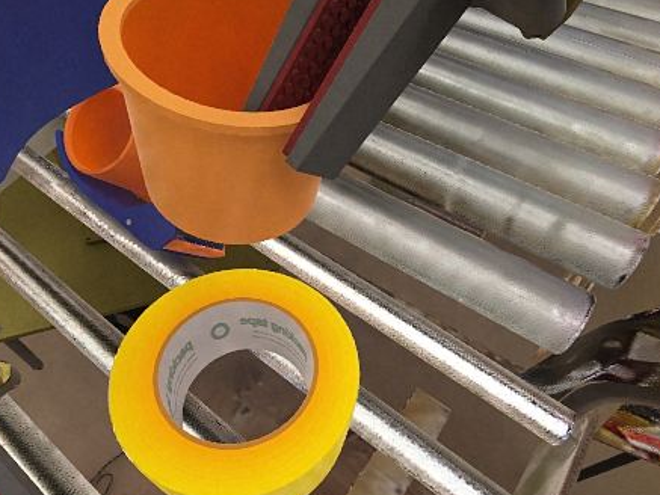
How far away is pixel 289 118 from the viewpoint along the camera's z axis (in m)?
0.12

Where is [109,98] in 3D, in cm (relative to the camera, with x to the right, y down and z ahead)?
(-17.5, -11.7, 35.2)

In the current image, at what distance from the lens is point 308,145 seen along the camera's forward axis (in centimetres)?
11.8

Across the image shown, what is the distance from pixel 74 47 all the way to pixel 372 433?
240 millimetres

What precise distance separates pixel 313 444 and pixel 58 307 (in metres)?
0.21

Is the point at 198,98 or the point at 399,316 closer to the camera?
the point at 198,98

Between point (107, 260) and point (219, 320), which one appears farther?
point (107, 260)

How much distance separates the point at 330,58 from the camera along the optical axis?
5.09 inches

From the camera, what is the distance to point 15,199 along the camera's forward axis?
2.939 ft

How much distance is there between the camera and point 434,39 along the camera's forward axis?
4.75 inches

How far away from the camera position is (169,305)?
230 millimetres

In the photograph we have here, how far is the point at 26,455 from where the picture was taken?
0.23 m

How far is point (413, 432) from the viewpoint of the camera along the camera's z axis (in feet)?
0.82

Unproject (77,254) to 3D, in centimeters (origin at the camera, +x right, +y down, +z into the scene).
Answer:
(-47.6, 1.5, 81.7)

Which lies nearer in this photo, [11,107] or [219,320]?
[11,107]

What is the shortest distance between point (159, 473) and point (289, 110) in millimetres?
155

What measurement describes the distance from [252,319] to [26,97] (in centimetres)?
14.6

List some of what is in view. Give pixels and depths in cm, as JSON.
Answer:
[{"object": "yellow tape roll", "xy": [156, 397], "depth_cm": 19.8}]
